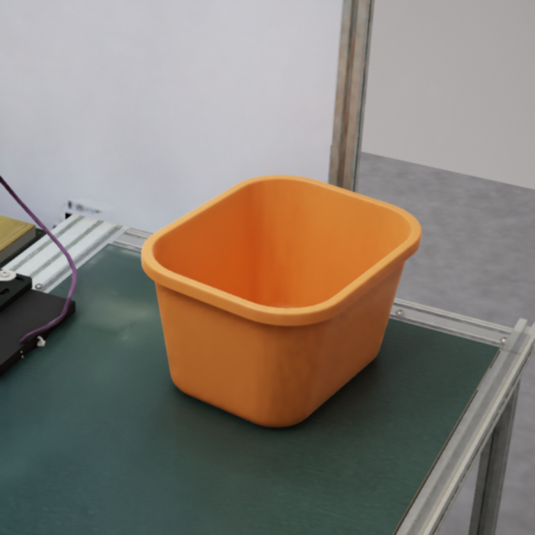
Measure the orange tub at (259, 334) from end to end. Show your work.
Actual span: about 30.1 cm
Edges: (143, 243), (382, 337)
Span in pixels = sqrt((382 - 143)^2 + (337 - 243)^2) = 257 px
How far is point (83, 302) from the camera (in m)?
1.731
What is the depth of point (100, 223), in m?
1.944
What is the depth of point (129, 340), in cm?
166.0
